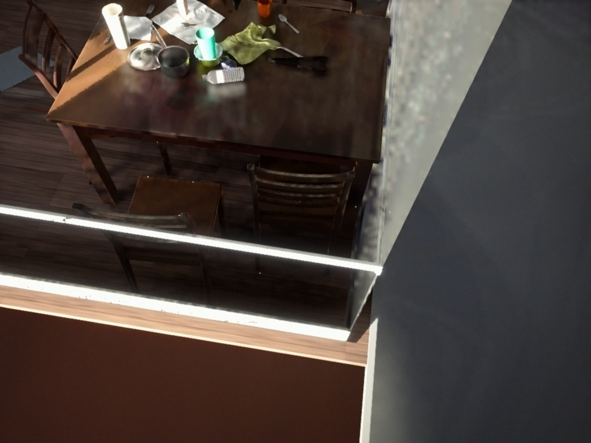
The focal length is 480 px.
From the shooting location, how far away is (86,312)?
2.484 m

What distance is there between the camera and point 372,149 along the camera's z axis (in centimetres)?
213.6

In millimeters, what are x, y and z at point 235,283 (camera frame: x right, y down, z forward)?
(-328, 337, 2600)

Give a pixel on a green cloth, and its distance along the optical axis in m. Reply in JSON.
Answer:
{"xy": [247, 45], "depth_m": 2.368}

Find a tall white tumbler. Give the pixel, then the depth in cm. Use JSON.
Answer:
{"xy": [119, 37], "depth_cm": 233.1}

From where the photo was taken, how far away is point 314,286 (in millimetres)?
2612

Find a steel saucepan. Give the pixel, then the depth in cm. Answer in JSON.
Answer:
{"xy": [167, 60], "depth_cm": 234.5}

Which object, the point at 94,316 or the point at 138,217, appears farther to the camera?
the point at 94,316

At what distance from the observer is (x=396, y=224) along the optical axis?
4.972ft

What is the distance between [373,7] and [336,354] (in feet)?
9.156

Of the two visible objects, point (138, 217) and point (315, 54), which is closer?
point (138, 217)

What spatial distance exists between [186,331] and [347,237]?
1.027 metres

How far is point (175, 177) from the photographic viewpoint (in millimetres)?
2929

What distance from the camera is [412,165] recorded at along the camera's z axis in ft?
4.582

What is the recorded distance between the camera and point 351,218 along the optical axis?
8.508 ft

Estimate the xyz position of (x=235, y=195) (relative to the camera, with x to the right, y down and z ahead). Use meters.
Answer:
(-0.360, -0.158, 2.883)

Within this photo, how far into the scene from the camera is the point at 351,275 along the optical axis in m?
2.500

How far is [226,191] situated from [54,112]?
103.8cm

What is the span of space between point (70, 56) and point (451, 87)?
220.4cm

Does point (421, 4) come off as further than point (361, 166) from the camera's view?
No

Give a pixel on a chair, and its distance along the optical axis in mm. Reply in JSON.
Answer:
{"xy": [274, 197], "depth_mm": 2336}
